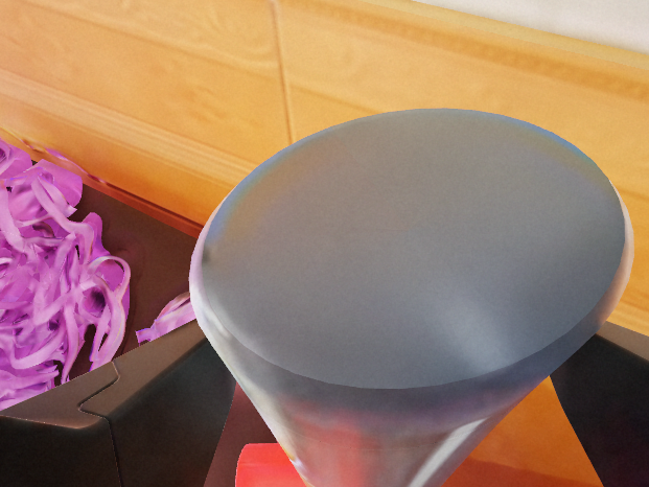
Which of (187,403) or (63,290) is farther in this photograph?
(63,290)

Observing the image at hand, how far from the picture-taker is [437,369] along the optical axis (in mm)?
62

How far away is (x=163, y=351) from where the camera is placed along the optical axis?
0.080 meters

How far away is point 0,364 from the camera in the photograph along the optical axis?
374 mm

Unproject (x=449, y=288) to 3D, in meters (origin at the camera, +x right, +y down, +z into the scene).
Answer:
(0.017, 0.006, 0.067)

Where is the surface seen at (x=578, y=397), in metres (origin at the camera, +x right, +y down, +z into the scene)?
(0.047, 0.028, 0.091)

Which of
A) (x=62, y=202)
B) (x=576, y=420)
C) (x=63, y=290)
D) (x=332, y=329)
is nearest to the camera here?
(x=332, y=329)

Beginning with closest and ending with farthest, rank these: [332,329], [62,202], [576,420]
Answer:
1. [332,329]
2. [576,420]
3. [62,202]

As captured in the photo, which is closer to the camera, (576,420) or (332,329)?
(332,329)

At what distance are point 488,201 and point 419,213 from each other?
0.010m

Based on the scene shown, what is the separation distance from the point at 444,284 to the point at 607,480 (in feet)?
0.163

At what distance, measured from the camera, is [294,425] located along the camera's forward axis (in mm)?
84

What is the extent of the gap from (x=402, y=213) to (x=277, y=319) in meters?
0.023

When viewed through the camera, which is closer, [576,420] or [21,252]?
[576,420]

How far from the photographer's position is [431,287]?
0.067 meters

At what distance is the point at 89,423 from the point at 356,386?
0.104 feet

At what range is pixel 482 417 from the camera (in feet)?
0.253

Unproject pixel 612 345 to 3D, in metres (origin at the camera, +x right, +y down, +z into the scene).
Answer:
(0.047, 0.017, 0.081)

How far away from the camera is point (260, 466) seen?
0.282m

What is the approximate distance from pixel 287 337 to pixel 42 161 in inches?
21.55

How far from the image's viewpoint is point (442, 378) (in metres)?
0.062

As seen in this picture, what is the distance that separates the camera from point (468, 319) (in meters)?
0.065
